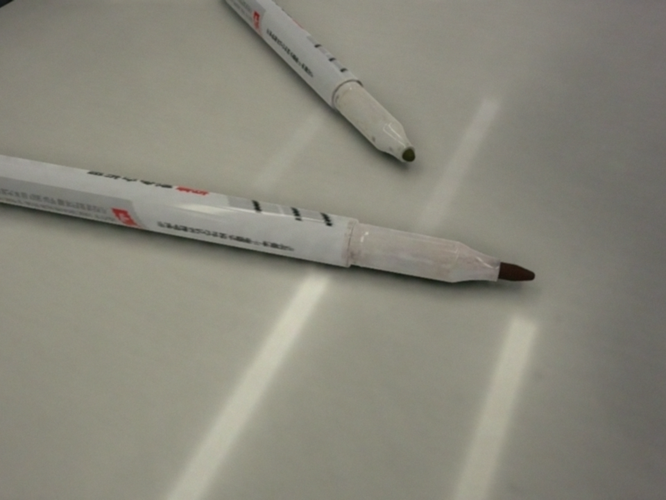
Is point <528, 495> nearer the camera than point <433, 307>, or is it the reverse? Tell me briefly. Point <528, 495> is in front.
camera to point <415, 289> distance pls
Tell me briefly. That's 12.4 centimetres.
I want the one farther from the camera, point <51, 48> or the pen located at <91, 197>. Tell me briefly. Point <51, 48> is the farther one.
